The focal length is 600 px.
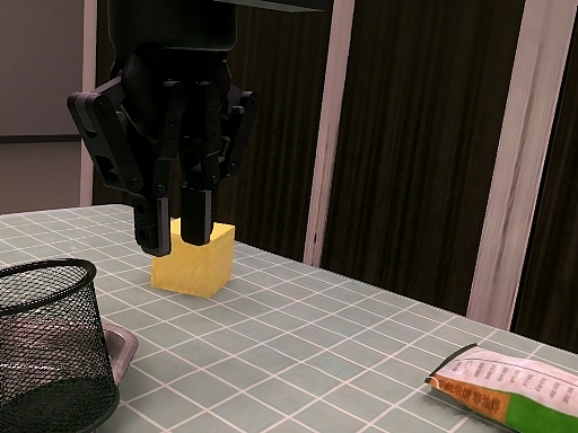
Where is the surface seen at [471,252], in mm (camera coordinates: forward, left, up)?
(865, -264, -51)

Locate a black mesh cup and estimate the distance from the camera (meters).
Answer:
(28,408), 0.409 meters

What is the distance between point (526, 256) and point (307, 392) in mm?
466

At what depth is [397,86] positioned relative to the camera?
3.351 ft

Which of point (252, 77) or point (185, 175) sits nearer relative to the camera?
point (185, 175)

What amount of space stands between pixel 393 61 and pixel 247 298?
553mm

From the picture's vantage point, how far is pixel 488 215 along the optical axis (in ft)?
2.705

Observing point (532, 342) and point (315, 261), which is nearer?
point (532, 342)

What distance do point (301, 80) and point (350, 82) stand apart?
0.357 ft

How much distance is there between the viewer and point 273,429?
431mm

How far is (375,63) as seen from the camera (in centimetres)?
107.8

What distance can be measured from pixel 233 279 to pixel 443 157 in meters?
0.394

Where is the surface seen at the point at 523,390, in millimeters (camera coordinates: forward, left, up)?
(447, -175, -130)

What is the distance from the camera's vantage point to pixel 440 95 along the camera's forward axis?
0.920m

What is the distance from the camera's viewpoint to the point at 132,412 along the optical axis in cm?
43.6

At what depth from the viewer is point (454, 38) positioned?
0.894 m

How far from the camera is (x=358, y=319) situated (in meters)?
0.645

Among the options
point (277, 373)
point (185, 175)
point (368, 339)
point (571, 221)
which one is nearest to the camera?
point (185, 175)
